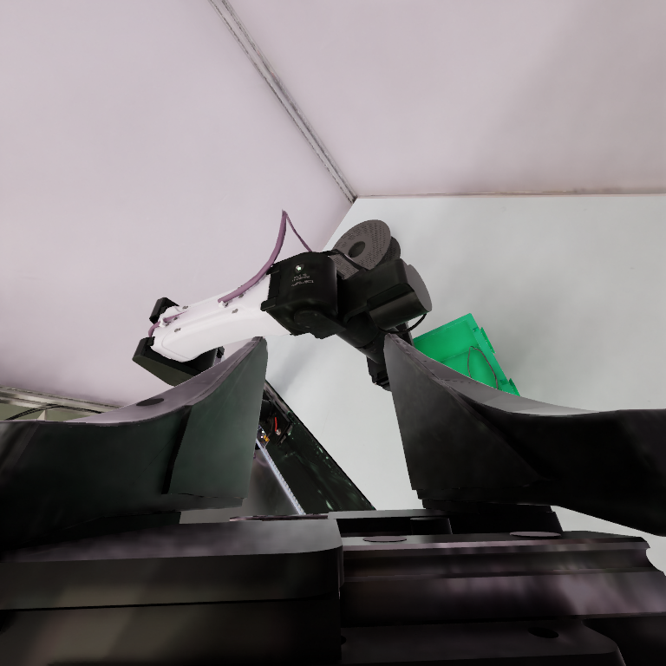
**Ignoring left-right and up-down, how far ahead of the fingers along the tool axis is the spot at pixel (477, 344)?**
138 mm

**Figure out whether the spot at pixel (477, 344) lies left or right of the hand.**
right

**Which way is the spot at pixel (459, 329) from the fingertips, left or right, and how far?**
208 mm right

